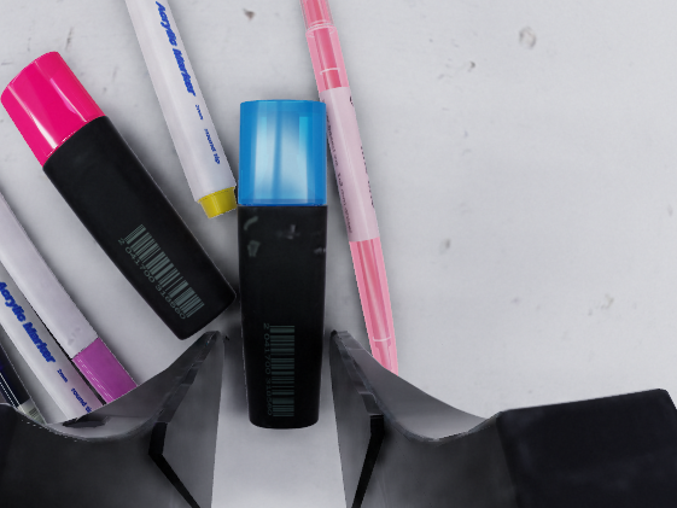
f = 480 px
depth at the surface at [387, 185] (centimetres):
16
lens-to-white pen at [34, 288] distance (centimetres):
14
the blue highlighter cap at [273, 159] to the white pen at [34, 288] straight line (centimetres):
9
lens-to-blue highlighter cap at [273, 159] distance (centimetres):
14
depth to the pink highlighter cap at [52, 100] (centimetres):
13
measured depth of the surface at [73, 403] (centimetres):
14
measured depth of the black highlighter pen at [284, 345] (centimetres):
15
